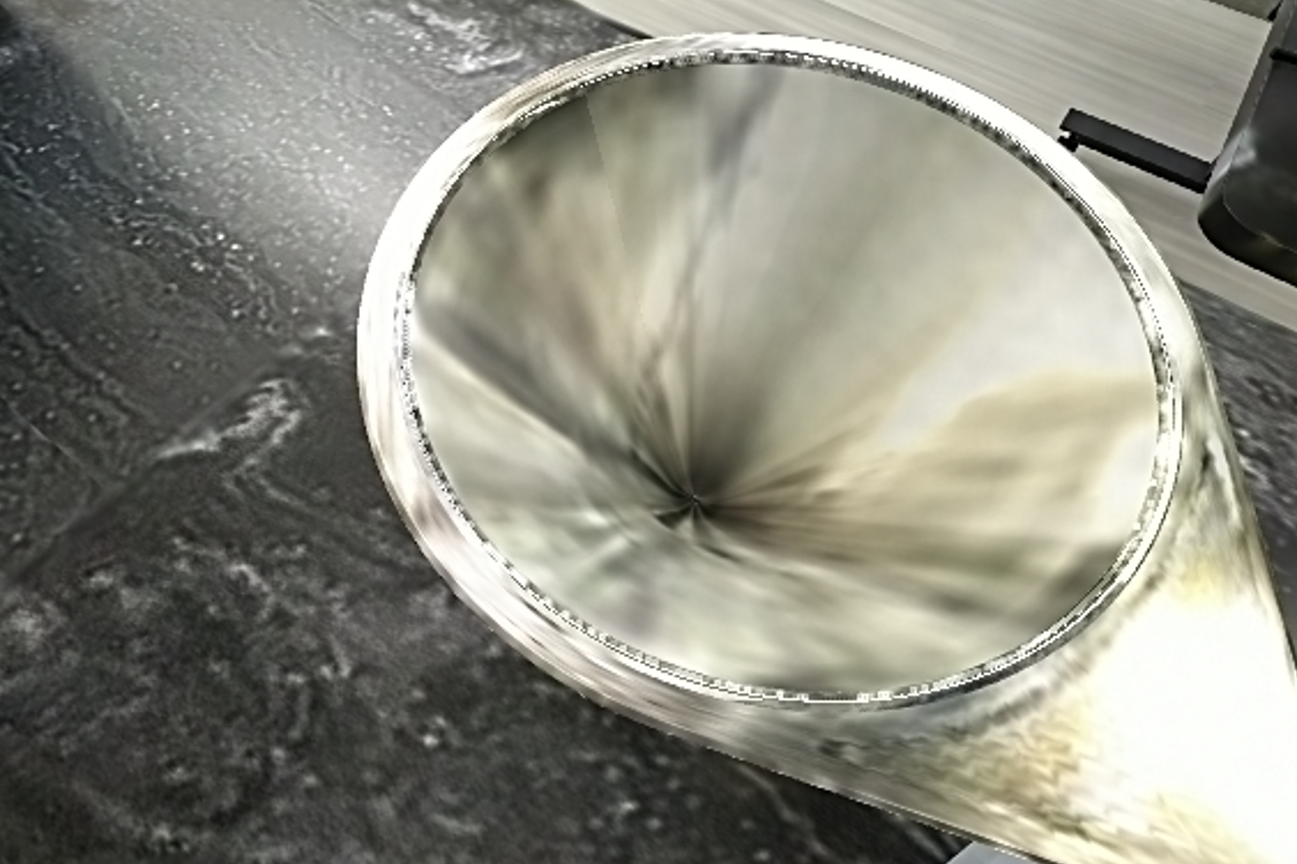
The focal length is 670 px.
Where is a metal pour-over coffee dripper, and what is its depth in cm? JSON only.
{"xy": [586, 328], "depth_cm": 12.4}
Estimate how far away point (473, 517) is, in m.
0.078
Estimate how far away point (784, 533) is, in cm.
12.6
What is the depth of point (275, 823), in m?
0.135
